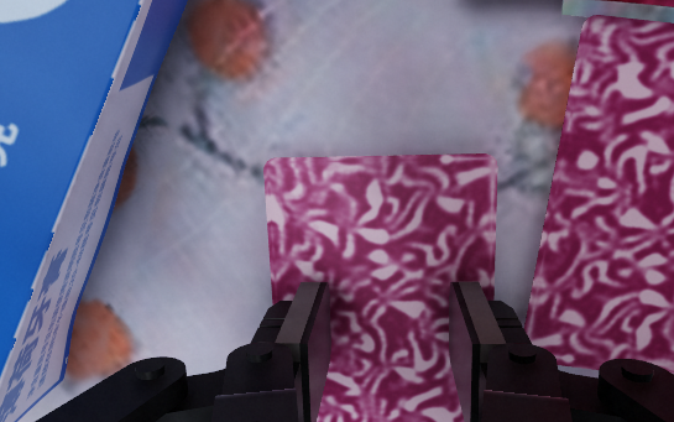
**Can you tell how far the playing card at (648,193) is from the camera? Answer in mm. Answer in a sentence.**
In this image, the depth of the playing card at (648,193) is roughly 146 mm.

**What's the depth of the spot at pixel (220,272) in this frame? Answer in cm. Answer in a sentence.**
From the lens, the spot at pixel (220,272) is about 16.3 cm away.

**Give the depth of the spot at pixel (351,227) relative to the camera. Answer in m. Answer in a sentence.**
The spot at pixel (351,227) has a depth from the camera of 0.154 m.

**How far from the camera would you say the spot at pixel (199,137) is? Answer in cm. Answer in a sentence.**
Along the camera's viewing axis, the spot at pixel (199,137) is 15.4 cm out.

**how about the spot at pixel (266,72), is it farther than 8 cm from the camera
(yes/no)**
Yes.

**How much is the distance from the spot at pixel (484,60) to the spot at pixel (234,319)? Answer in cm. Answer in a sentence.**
The distance separating the spot at pixel (484,60) and the spot at pixel (234,319) is roughly 9.2 cm.

